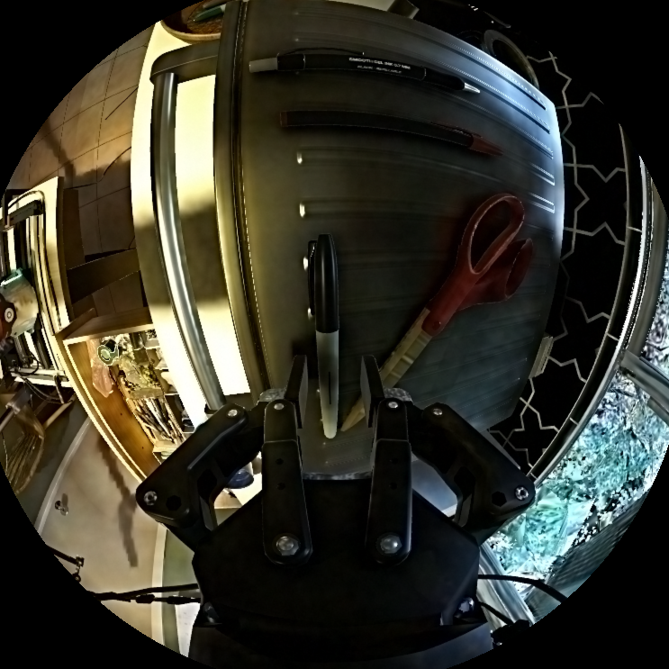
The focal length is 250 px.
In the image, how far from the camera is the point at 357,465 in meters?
0.210

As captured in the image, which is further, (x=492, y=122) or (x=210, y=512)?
(x=492, y=122)

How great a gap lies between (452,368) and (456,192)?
0.135m

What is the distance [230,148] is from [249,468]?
0.584 metres

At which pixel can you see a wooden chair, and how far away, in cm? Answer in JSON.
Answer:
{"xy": [64, 407], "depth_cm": 80.7}

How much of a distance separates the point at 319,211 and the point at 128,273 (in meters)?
1.082

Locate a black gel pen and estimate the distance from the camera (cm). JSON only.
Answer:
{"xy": [325, 61], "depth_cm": 6.6}

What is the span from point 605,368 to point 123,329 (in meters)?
0.860

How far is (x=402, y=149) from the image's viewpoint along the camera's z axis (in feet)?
0.345

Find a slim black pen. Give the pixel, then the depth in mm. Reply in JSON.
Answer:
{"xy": [291, 120], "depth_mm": 81}

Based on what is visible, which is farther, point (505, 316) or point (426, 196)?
point (505, 316)

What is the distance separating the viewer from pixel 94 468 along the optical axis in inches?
28.89

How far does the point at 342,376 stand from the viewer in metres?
0.159

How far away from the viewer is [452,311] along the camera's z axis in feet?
0.473

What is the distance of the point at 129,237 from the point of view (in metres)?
0.926

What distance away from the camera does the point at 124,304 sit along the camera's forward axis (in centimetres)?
106.2

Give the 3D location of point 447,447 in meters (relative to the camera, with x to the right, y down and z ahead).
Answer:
(0.049, 0.049, 0.091)

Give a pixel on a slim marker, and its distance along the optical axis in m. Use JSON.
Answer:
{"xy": [323, 348], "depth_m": 0.132}

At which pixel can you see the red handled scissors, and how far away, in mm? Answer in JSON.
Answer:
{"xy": [432, 317], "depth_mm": 143}

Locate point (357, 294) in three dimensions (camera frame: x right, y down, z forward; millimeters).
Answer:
(13, -22, 137)

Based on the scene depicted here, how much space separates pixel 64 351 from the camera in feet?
1.100
